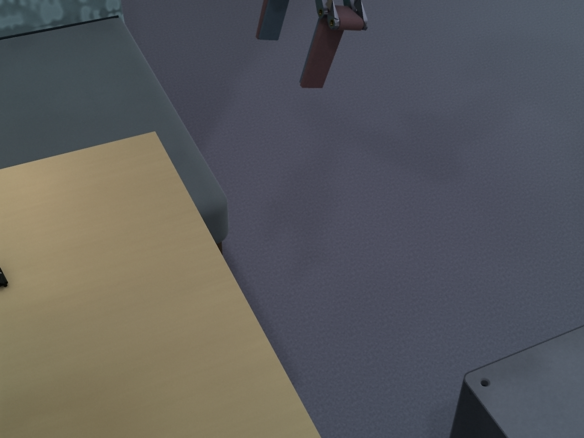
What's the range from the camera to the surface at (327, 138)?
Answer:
6.5 feet.
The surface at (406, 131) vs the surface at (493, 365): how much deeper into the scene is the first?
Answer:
3.2 feet.
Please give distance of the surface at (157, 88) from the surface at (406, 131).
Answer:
2.7 feet.
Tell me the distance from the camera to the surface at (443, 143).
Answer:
6.4 feet.
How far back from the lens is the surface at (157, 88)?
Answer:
4.3 feet.
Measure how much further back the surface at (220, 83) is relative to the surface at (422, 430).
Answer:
2.4 feet.
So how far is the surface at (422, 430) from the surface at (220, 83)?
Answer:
3.5 feet.
